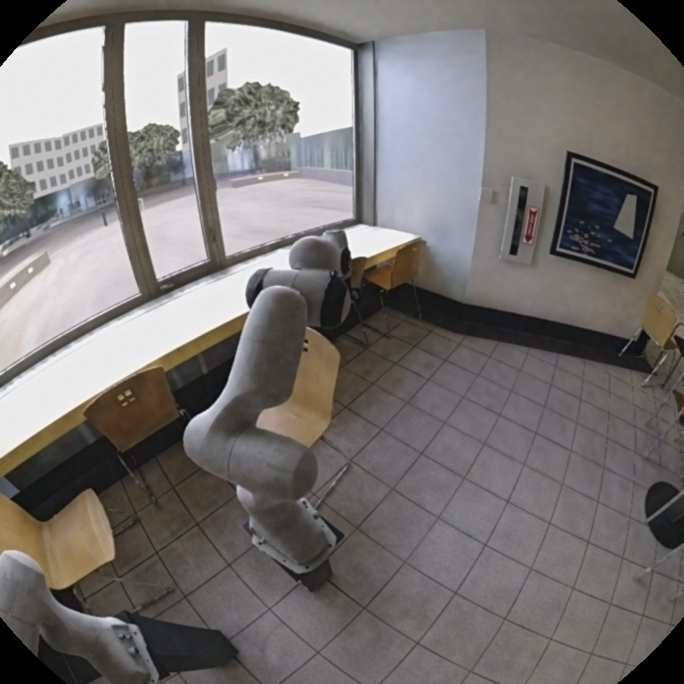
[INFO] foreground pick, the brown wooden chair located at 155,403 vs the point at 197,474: The brown wooden chair located at 155,403
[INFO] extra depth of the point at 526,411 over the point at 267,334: 4.6 ft
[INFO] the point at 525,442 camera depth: 5.4 ft
